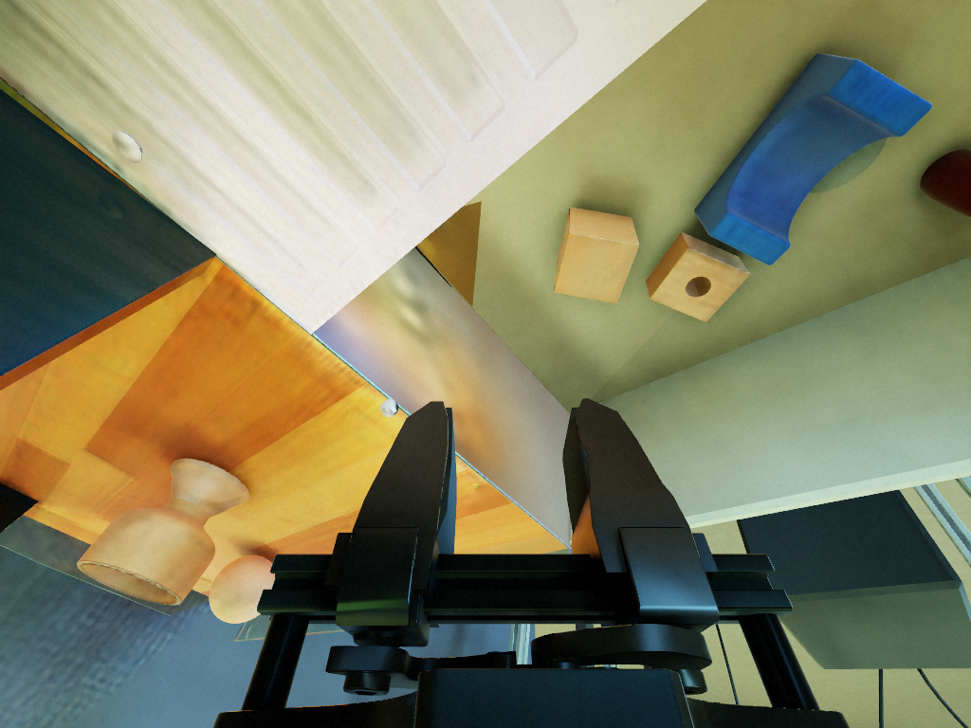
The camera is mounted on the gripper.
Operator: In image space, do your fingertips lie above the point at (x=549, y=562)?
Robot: Yes.
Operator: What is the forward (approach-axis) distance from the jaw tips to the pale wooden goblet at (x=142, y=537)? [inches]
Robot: Something like 0.2 in.
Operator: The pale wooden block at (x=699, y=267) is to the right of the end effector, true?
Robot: Yes
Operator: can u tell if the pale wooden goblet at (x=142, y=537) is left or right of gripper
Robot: Easy: left.
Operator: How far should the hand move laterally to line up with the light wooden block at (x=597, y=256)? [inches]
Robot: 1.6 in right to line up with the light wooden block at (x=597, y=256).
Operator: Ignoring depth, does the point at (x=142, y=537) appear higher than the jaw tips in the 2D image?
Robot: No.
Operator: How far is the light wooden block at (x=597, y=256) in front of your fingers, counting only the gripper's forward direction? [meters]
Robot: Roughly 0.082 m.
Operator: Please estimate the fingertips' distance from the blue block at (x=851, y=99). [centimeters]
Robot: 14.4 cm from the fingertips.
